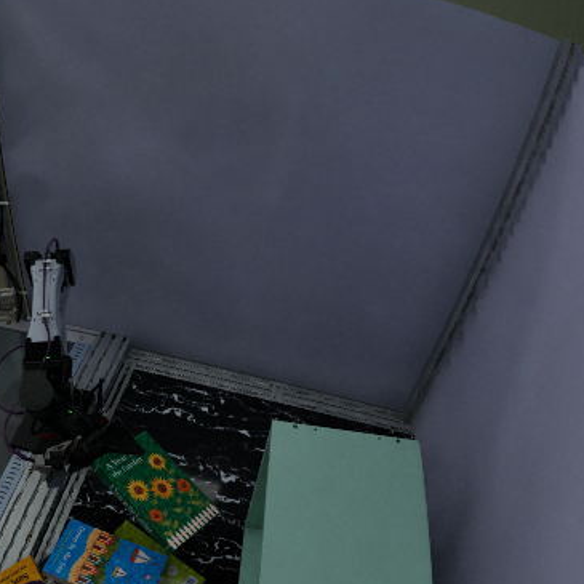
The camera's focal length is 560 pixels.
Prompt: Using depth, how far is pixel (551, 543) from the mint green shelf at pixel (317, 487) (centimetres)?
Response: About 33.2 cm

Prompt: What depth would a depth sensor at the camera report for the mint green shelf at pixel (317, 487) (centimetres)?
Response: About 75.2 cm

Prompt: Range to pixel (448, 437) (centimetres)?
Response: About 108.5 cm

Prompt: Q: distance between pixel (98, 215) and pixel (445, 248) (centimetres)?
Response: About 72.9 cm

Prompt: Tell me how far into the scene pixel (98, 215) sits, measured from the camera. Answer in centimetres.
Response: About 117.3 cm

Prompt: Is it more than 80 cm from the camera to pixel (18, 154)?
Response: Yes

